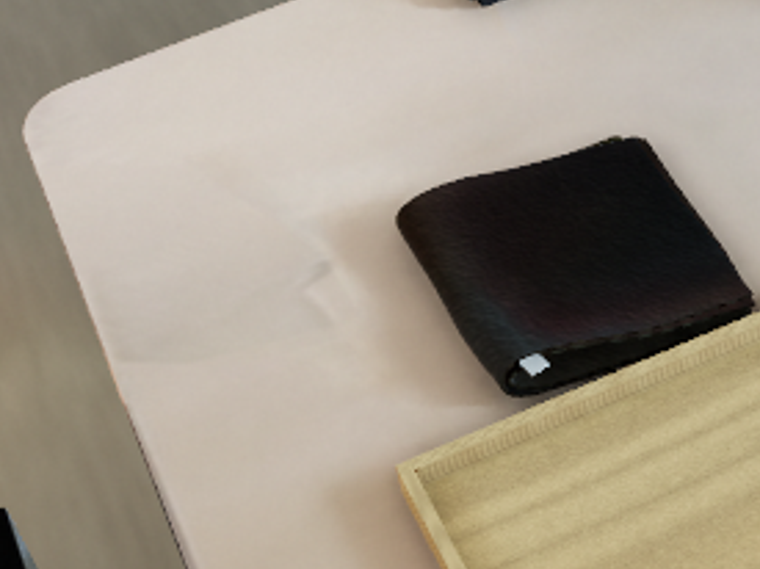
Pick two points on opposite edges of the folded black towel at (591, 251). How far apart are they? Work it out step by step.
True span ≈ 16.4 cm
Edge pixels: (448, 312), (693, 208)
Apparent span = √((693 - 448)² + (312 - 208)²) = 266 px
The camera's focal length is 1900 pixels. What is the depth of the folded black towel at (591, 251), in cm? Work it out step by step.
Distance from the camera = focal length · true span / apparent span = 1900 · 16.4 / 266 = 117.1 cm
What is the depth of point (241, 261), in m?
1.18
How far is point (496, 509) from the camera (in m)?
1.02
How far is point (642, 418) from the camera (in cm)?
105.2
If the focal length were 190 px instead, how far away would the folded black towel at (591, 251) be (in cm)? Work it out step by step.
Distance from the camera = focal length · true span / apparent span = 190 · 16.4 / 266 = 11.7 cm
